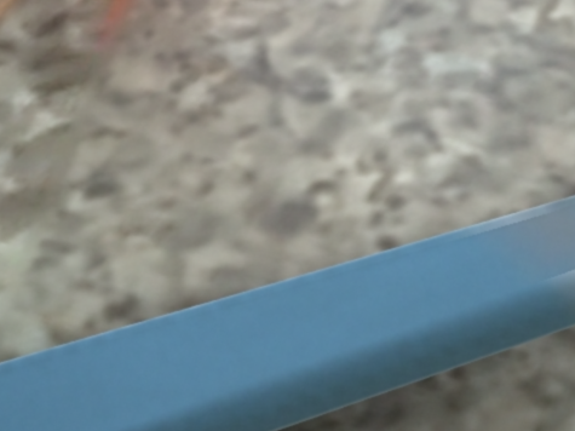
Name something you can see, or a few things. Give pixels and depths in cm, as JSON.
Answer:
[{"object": "blue-handled metal utensil", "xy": [557, 264], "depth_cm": 23.3}]

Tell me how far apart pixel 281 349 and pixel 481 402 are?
2.8 cm

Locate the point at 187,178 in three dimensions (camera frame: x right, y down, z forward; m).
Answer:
(-0.014, -0.005, 0.274)

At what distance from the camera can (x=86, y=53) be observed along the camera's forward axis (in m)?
0.293

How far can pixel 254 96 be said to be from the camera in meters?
0.284

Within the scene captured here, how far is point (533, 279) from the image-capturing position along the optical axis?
23.3 cm

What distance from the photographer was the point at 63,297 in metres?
0.262

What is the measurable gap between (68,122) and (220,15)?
29 mm

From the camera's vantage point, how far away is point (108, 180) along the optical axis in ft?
0.904

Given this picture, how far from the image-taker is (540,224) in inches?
9.35

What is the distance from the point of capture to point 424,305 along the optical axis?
0.763 ft

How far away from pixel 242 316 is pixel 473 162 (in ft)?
0.166

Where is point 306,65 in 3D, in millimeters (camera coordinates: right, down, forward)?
(3, -22, 287)

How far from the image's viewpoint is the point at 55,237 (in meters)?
0.269
